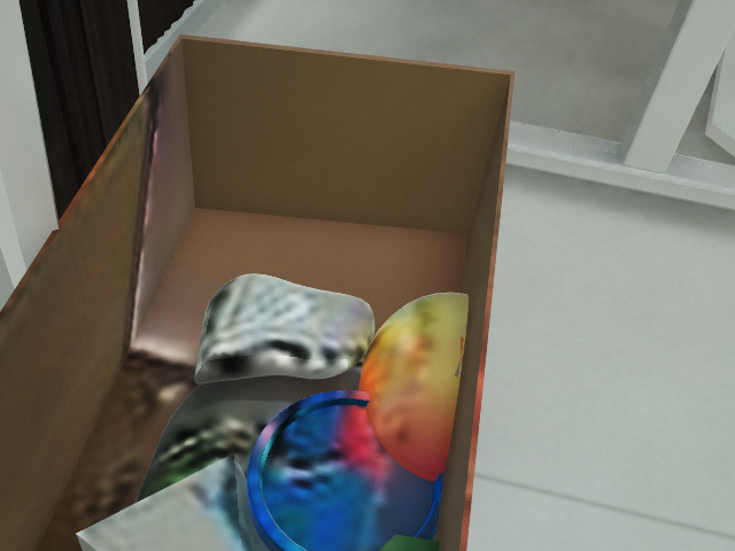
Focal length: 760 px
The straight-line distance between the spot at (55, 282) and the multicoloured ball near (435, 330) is 17.7 cm.
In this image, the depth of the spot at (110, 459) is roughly 39.5 cm.
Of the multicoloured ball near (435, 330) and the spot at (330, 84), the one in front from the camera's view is the multicoloured ball near (435, 330).
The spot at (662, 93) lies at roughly 80.1 cm from the camera.
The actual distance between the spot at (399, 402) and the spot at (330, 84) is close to 20.9 cm.
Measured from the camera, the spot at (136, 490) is 38.5 cm away.
